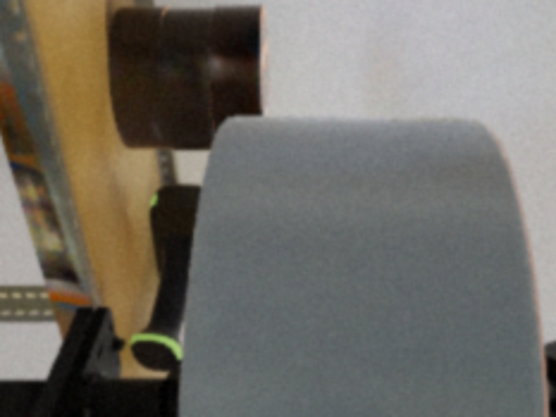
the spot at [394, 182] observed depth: 12.5 centimetres
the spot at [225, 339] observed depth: 10.9 centimetres
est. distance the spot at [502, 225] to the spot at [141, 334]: 64.5 centimetres
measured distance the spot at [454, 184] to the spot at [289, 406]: 4.5 centimetres
